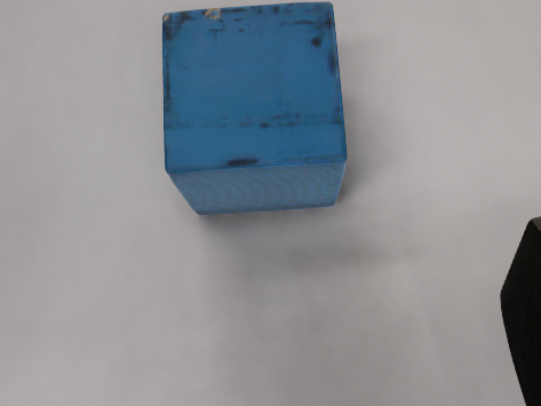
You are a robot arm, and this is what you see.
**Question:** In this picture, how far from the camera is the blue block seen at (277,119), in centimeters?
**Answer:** 15.5

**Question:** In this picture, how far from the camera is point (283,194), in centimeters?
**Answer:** 18.0

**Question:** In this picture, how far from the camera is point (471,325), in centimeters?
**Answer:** 18.6

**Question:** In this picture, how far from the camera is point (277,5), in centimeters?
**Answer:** 16.4

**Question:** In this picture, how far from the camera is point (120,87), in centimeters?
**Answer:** 21.5

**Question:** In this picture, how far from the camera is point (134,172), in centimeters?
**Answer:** 20.6

